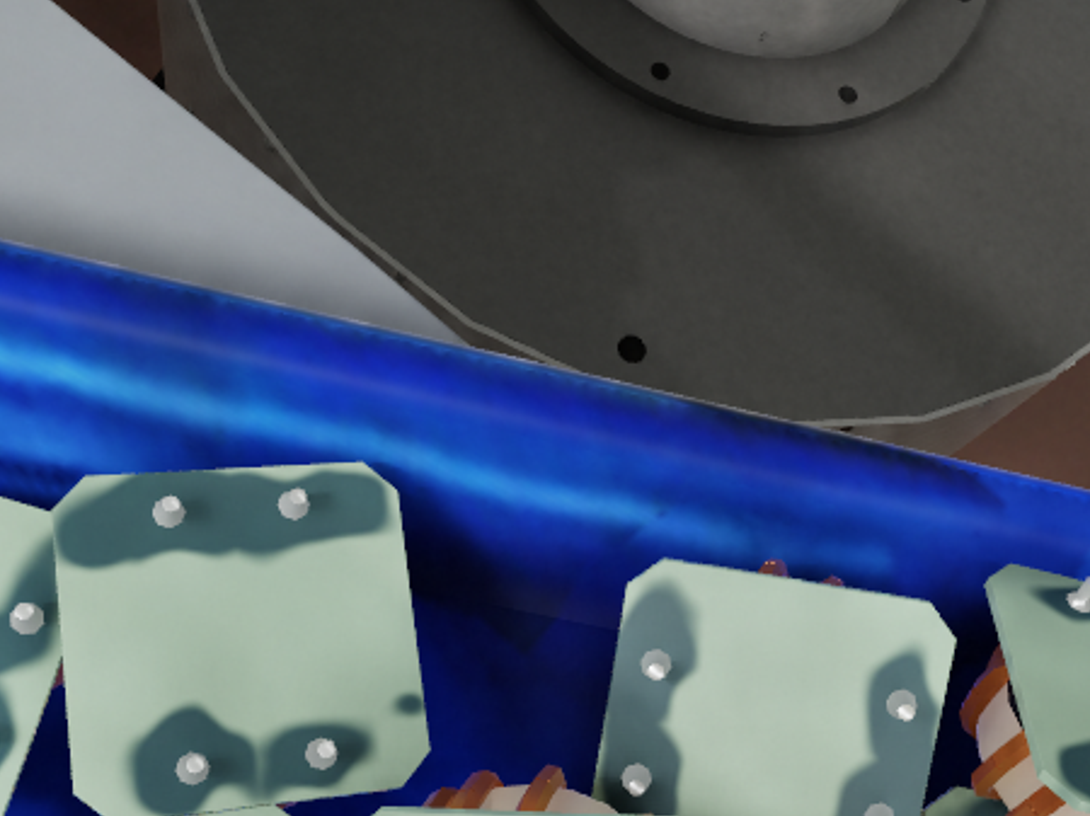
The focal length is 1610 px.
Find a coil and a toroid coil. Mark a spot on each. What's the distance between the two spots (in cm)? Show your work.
Coil: at (696, 703), depth ≈ 17.5 cm
Toroid coil: at (289, 650), depth ≈ 17.0 cm
Gap across the image ≈ 4.3 cm
Depth gap = 17.5 - 17.0 = 0.5 cm
Total distance = √(gap across the image² + depth gap²) = √(4.3² + 0.5²) = 4.3 cm
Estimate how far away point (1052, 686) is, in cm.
17.6
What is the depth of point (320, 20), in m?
0.67
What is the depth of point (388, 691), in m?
0.17
